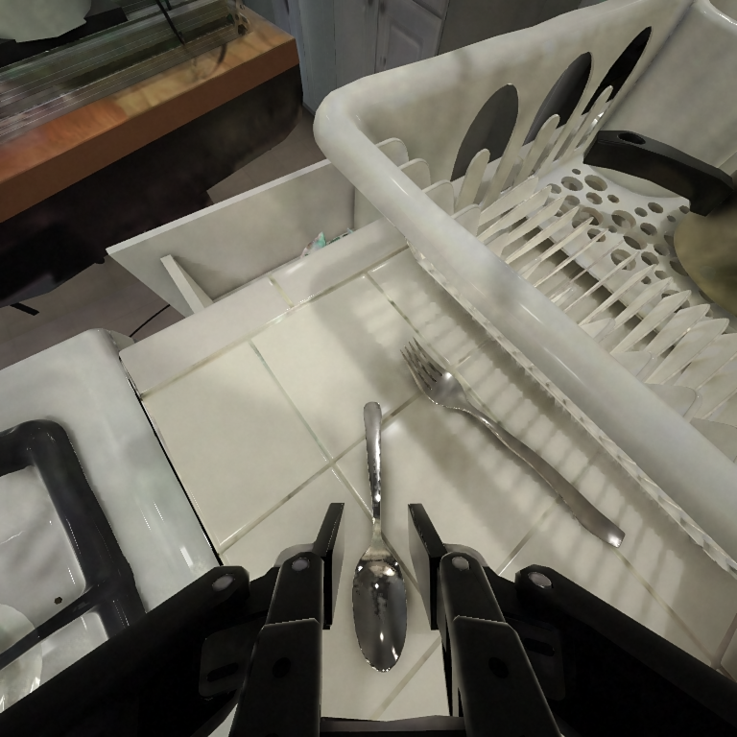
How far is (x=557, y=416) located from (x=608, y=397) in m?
0.141

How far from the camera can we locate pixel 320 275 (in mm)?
207

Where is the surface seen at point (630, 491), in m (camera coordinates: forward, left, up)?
(0.167, -0.180, -0.085)

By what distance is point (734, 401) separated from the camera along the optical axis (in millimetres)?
170

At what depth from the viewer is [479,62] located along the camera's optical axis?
0.395 feet

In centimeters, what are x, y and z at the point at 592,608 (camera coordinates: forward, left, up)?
(5.4, -5.0, -5.3)

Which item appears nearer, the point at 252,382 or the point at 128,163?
the point at 252,382

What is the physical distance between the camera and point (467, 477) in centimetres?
16.2

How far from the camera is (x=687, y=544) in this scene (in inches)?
6.23

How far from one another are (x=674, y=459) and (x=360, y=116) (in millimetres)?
158

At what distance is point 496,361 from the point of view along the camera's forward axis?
192 millimetres

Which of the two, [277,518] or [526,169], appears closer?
[277,518]

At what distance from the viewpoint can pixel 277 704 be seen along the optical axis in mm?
34

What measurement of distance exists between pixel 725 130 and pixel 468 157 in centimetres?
168.0

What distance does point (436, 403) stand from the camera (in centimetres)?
17.4

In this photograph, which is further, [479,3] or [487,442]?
[479,3]

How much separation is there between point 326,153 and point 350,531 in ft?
0.630
